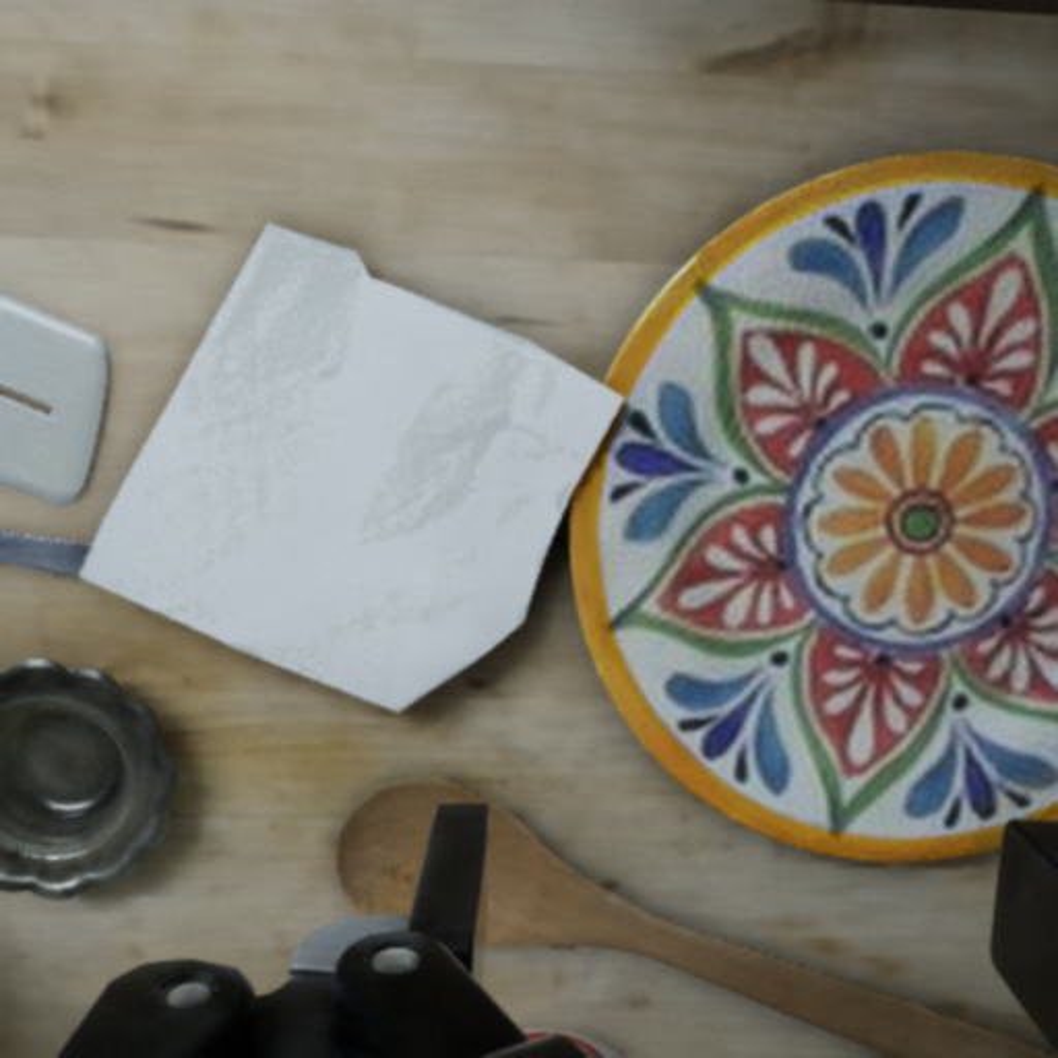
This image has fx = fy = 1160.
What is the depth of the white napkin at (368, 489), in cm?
41.4
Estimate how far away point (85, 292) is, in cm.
41.5
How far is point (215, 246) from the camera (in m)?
0.415
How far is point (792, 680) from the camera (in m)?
0.448
